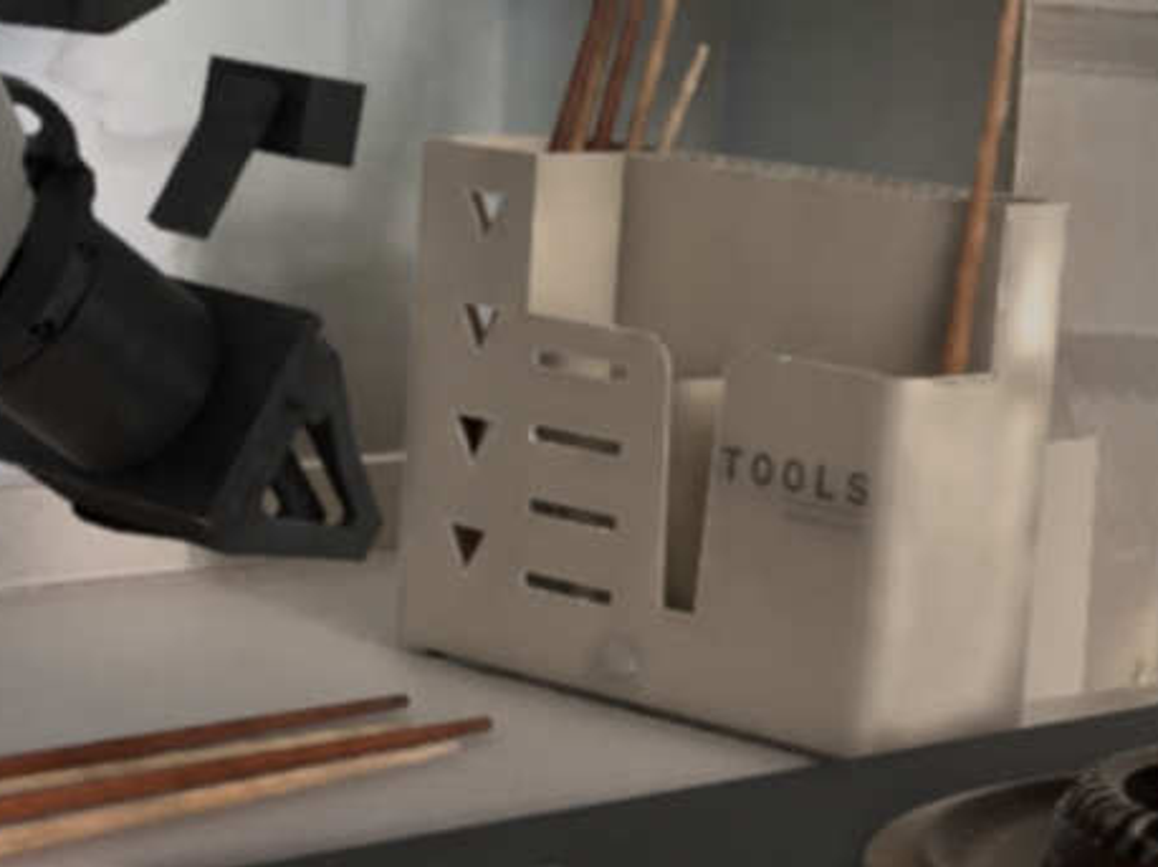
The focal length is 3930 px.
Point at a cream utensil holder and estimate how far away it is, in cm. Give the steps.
Location: (731, 347)
Edge pixels: (695, 717), (747, 159)
Span in the image = √((747 − 695)² + (717 − 159)²) = 560 px
Physical span ≈ 18.4 cm
Distance from the camera = focal length × physical span / span in the image = 3930 × 18.4 / 560 = 129.1 cm
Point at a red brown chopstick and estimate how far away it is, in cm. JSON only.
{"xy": [438, 731], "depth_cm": 124.2}
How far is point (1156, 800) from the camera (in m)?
1.11
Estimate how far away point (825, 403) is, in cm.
122.2
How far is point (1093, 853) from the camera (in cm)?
105.4
